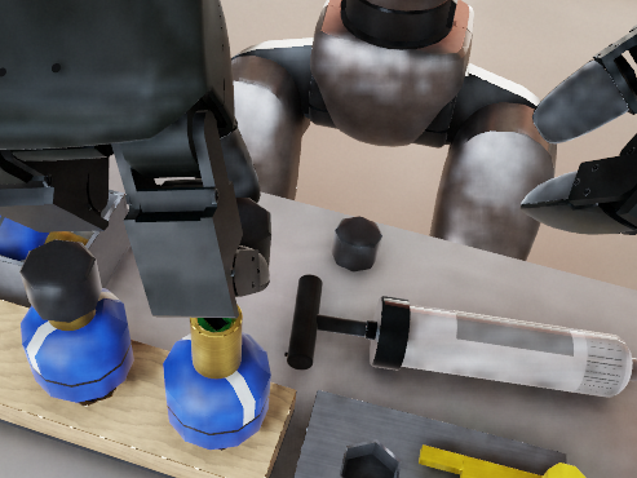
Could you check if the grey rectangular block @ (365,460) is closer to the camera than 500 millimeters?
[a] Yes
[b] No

a

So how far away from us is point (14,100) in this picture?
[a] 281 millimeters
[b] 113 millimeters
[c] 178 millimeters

c

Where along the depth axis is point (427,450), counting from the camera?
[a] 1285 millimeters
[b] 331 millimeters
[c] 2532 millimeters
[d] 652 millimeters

b

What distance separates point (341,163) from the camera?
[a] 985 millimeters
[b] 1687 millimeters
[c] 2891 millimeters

b

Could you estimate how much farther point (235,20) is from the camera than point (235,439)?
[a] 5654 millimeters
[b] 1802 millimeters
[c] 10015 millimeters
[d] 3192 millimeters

b

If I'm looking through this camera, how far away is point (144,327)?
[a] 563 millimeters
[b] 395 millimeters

b

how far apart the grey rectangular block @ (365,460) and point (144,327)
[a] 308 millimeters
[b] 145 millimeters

b

